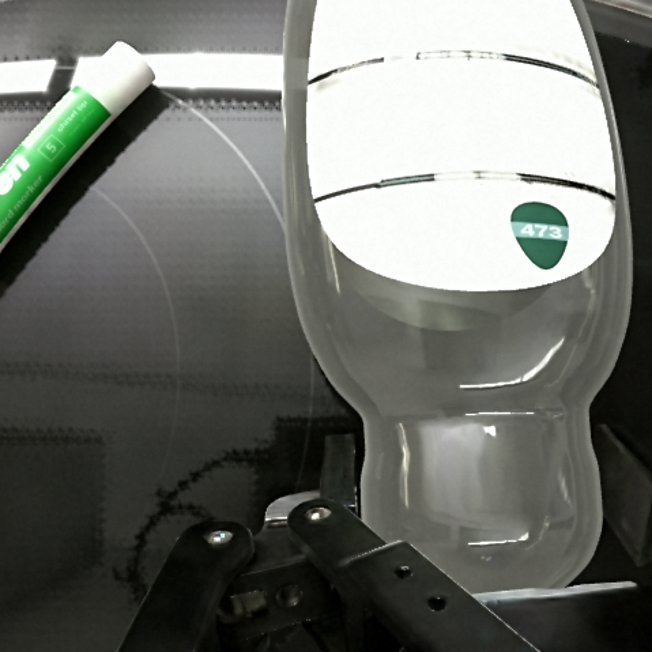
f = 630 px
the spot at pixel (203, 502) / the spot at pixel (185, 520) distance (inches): 0.3
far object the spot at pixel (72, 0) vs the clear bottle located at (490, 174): spot at pixel (72, 0)
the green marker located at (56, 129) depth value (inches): 7.1
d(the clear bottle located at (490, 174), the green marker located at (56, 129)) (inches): 5.1
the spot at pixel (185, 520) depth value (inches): 6.8
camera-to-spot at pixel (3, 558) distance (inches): 6.8
